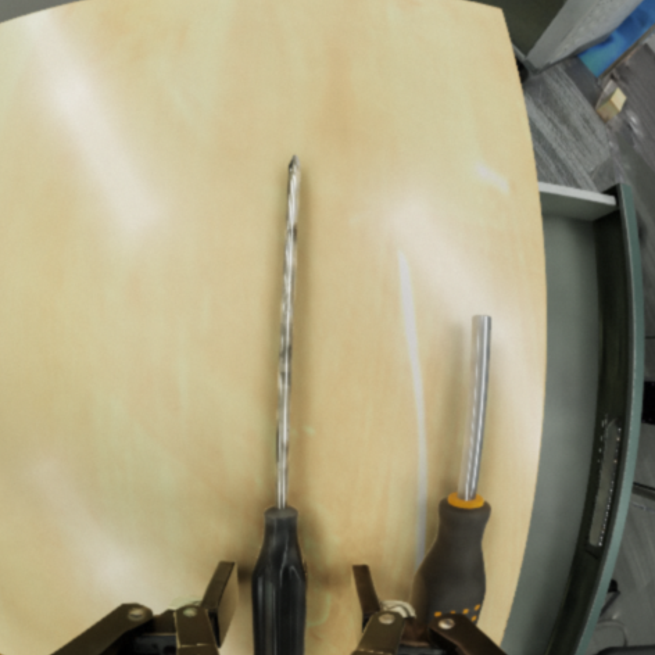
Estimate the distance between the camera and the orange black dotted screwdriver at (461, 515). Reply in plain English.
Roughly 0.143 m.
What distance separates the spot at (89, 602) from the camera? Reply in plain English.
0.153 m from the camera.
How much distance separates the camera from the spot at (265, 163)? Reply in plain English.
Maybe 0.167 m.
